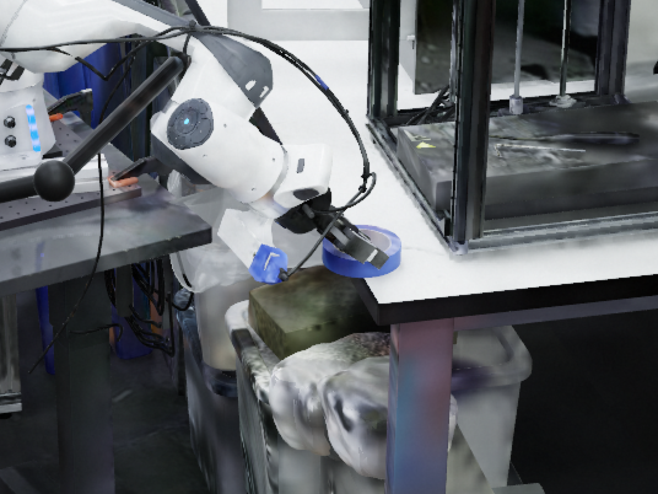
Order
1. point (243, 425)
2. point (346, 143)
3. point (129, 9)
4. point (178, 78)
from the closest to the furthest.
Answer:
1. point (129, 9)
2. point (346, 143)
3. point (243, 425)
4. point (178, 78)

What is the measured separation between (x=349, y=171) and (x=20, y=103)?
491 mm

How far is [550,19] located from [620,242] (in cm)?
52.6

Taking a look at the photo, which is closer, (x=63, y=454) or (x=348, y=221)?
(x=348, y=221)

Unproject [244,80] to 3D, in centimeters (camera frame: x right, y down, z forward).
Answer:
(-10.4, -20.6, 346.9)

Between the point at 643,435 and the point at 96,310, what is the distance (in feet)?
3.87

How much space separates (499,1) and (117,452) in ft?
4.06

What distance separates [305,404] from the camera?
3.90 m

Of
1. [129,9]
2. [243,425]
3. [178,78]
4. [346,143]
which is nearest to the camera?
[129,9]

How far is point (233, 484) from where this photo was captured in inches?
182.17

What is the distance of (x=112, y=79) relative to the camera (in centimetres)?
487.9

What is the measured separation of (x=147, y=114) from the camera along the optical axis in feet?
16.80

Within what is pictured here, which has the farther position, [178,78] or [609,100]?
[178,78]

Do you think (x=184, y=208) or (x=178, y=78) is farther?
(x=178, y=78)

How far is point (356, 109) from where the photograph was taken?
4075mm

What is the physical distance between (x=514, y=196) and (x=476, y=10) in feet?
1.11

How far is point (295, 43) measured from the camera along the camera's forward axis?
14.070 feet

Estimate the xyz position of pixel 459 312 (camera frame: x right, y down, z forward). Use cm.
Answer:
(16.7, 8.4, 358.4)

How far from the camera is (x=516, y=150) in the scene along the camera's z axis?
12.411 ft

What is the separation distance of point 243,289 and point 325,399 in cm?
63.8

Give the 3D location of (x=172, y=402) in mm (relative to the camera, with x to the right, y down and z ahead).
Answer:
(-282, 280, 5048)

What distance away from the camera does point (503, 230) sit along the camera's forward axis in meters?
3.67

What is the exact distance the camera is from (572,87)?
416.3 cm
